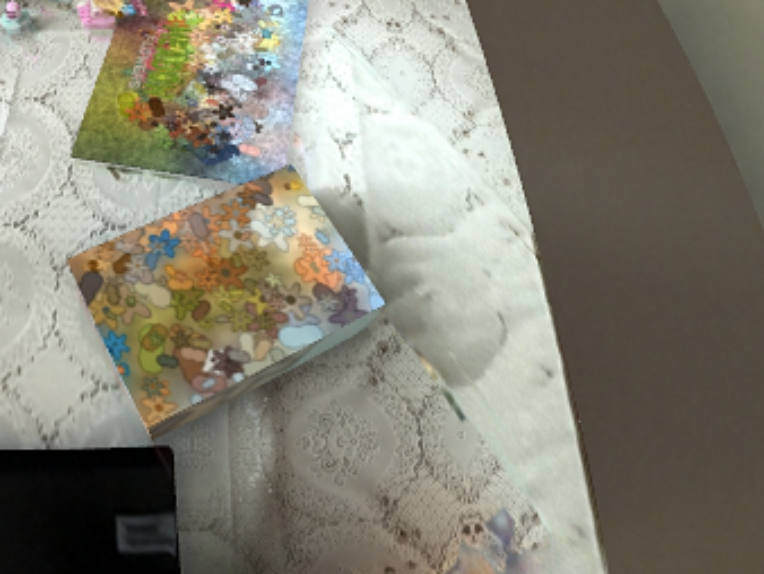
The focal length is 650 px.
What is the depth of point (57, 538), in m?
0.42
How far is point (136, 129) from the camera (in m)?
0.63
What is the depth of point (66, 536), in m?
0.42
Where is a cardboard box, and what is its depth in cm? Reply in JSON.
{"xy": [209, 274], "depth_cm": 51.4}
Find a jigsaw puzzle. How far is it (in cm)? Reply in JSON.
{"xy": [163, 109], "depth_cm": 64.8}
